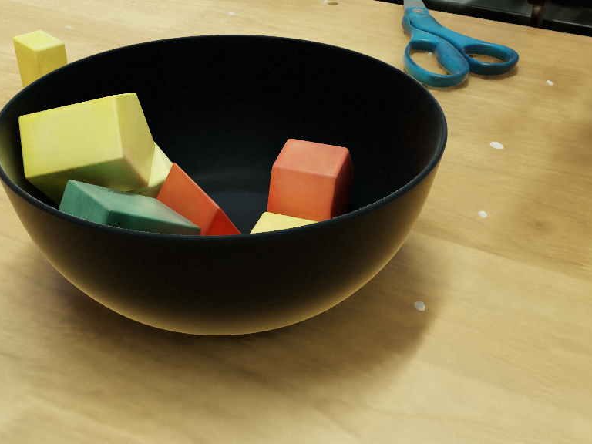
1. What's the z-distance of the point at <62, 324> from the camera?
30.4 cm
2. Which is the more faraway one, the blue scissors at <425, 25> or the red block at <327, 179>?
The blue scissors
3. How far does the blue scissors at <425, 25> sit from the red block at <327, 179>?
27.8 cm
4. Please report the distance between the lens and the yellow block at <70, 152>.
30.2 cm
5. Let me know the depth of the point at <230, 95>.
38.7 cm
